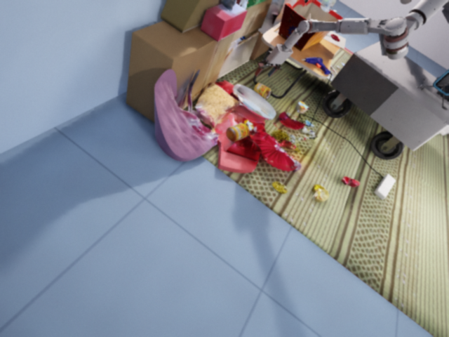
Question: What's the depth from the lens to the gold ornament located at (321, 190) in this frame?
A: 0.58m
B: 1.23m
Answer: B

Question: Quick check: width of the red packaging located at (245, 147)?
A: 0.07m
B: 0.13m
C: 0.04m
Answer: B

